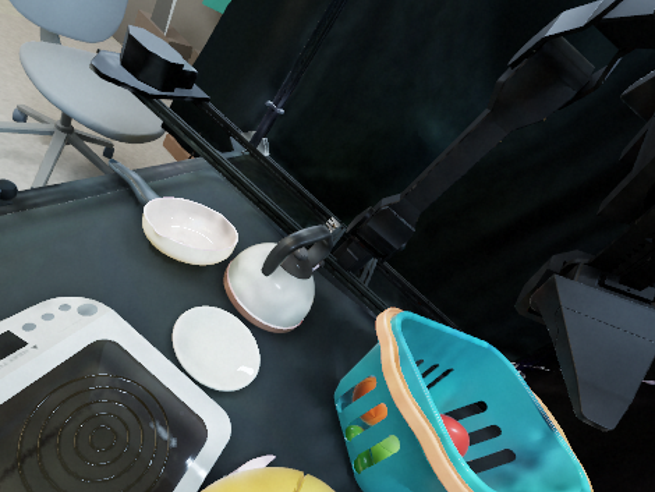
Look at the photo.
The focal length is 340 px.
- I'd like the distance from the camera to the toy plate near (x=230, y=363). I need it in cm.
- about 31.9 cm
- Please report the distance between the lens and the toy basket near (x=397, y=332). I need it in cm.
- about 32.3 cm
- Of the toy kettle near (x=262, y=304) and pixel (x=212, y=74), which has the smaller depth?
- the toy kettle near (x=262, y=304)
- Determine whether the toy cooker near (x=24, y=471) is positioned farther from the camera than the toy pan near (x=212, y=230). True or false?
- false
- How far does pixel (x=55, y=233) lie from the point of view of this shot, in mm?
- about 288 mm
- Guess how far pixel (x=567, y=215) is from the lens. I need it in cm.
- about 69.5 cm
